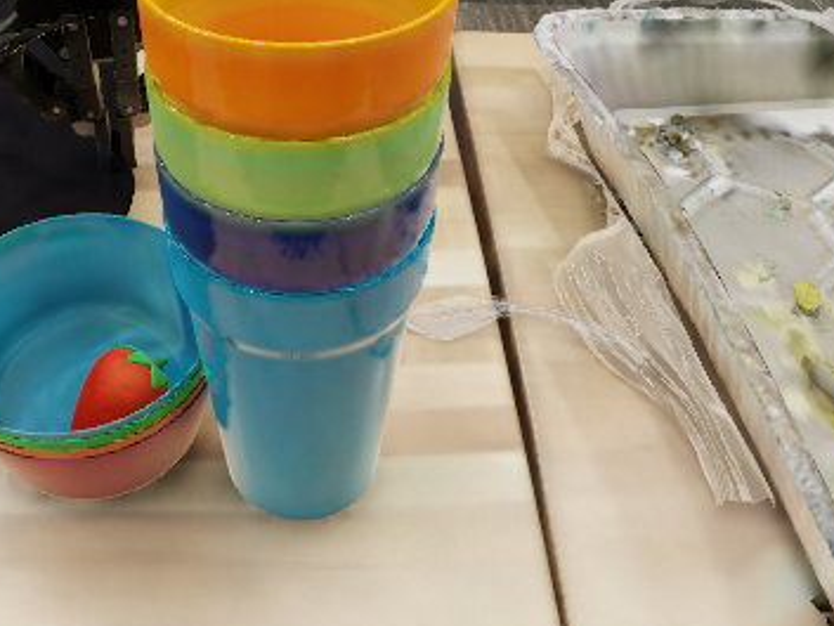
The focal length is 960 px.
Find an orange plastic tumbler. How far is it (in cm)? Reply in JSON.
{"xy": [379, 24], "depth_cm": 29.7}
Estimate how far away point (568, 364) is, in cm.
45.6
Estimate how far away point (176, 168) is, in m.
0.261
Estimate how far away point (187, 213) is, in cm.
26.7
